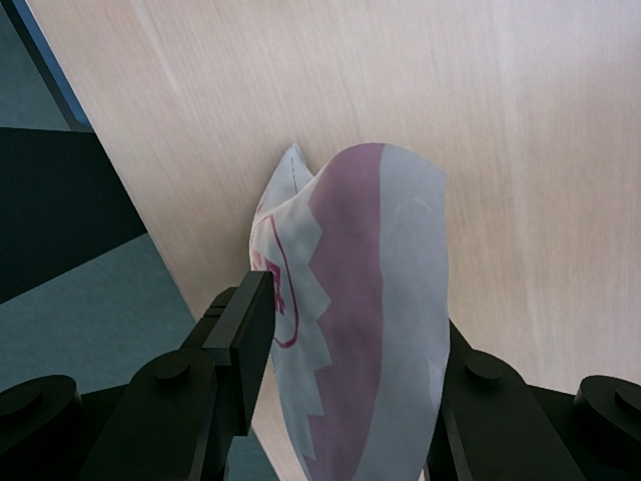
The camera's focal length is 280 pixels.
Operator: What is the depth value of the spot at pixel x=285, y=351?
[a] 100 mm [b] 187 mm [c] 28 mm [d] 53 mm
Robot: [a] 100 mm
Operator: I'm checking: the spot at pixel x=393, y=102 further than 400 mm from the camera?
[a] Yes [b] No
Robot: [b] No
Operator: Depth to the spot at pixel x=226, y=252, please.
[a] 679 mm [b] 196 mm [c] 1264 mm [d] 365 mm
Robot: [b] 196 mm
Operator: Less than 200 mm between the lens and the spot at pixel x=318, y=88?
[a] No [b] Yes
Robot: [b] Yes
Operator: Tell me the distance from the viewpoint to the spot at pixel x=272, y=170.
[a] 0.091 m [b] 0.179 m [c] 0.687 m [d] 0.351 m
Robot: [b] 0.179 m
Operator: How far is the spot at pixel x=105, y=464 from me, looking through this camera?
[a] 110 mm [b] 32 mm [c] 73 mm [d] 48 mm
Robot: [b] 32 mm
